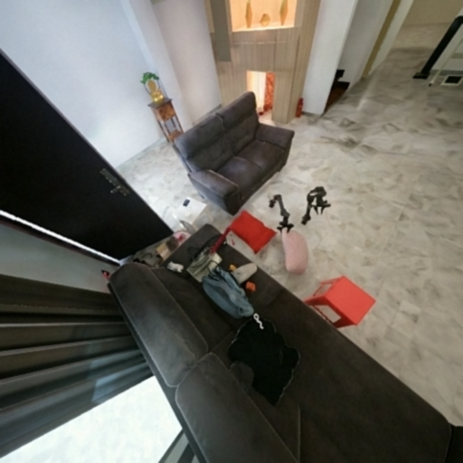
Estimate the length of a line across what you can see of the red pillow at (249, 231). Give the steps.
True size: about 34.8 cm
Edge pixels: (242, 240), (260, 221)
Size in pixels = sqrt((260 - 242)^2 + (240 - 221)^2) = 26 px
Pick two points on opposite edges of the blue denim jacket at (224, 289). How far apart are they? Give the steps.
True size: about 34.2 cm
Edge pixels: (214, 276), (244, 315)
Size in pixels = sqrt((244 - 214)^2 + (315 - 276)^2) = 49 px
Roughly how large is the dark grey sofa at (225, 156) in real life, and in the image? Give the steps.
True size: about 144.3 cm
Edge pixels: (194, 187), (260, 122)
Size in pixels = sqrt((260 - 194)^2 + (187 - 122)^2) = 93 px
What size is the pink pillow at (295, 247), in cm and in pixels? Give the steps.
True size: about 46.5 cm
Edge pixels: (293, 230), (298, 274)
Size in pixels = sqrt((298 - 293)^2 + (274 - 230)^2) = 44 px
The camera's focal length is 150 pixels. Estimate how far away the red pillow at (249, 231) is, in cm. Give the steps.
Distance = focal length * true size / size in pixels = 150 * 34.8 / 26 = 200.8 cm
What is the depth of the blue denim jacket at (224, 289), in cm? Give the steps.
Distance = focal length * true size / size in pixels = 150 * 34.2 / 49 = 104.7 cm
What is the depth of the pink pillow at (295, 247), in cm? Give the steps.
Distance = focal length * true size / size in pixels = 150 * 46.5 / 44 = 158.5 cm
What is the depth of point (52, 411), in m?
0.538
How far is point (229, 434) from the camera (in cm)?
55.7
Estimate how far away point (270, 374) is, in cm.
86.2
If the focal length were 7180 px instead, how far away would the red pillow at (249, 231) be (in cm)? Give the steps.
Distance = focal length * true size / size in pixels = 7180 * 34.8 / 26 = 9610.2 cm
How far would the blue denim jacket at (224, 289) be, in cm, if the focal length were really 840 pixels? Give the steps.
Distance = focal length * true size / size in pixels = 840 * 34.2 / 49 = 586.3 cm
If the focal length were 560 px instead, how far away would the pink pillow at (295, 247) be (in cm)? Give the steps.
Distance = focal length * true size / size in pixels = 560 * 46.5 / 44 = 591.8 cm
